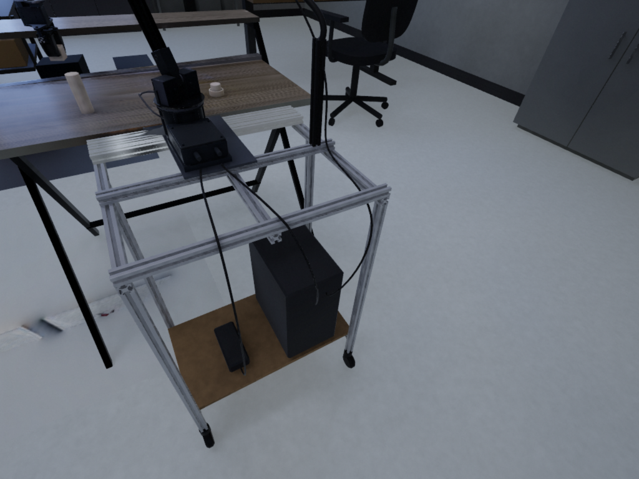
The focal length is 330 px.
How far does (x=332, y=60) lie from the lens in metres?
2.26

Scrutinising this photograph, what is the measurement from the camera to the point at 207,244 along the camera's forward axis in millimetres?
525

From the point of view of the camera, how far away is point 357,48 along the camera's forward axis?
7.621ft

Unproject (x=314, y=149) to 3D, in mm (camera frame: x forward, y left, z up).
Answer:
(766, 12, 208)

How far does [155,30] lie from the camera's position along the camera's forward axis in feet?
2.07

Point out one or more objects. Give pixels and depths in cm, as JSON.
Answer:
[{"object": "tall light wooden cylinder", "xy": [76, 90], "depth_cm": 79.5}]

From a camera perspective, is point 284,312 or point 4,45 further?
point 4,45

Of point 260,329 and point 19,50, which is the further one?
point 19,50

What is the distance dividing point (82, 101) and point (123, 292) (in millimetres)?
608

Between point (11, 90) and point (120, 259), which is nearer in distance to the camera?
point (120, 259)

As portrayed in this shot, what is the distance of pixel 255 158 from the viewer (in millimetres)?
699

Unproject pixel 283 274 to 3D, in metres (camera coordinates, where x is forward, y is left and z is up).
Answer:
(0.808, 0.087, -0.086)

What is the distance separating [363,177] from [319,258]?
9.74 inches

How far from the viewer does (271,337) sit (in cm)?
101.7

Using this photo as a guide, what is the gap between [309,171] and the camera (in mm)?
920

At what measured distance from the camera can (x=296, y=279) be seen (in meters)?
0.80

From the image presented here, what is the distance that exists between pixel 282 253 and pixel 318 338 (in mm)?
296

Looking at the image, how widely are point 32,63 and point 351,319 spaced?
7.592 ft
